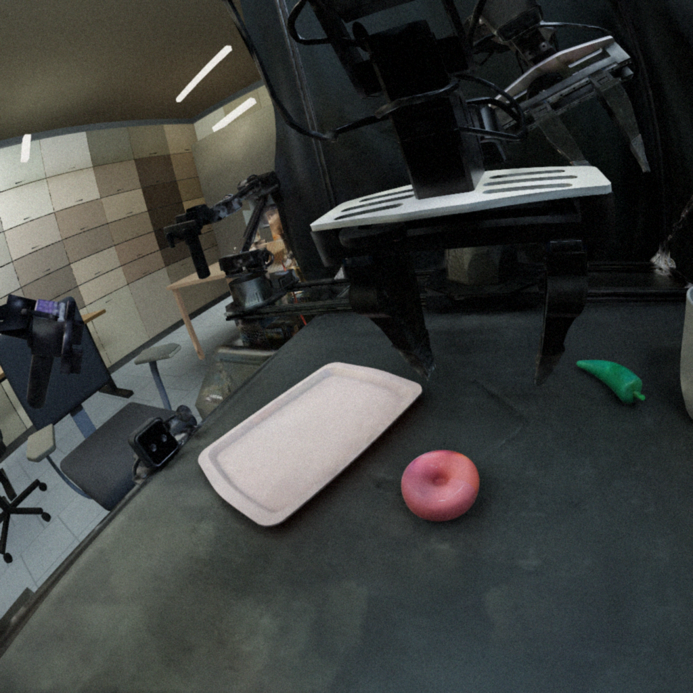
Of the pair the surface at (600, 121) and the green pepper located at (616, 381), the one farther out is the surface at (600, 121).
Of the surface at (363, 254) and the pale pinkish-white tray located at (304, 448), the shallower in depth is the surface at (363, 254).
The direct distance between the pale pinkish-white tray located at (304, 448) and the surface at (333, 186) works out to twenty-six inches.
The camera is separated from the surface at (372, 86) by five inches.
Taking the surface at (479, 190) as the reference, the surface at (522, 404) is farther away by seven inches.
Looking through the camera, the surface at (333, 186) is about thirty inches away.
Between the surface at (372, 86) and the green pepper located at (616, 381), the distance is thirteen inches.
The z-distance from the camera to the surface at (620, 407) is ten inches.
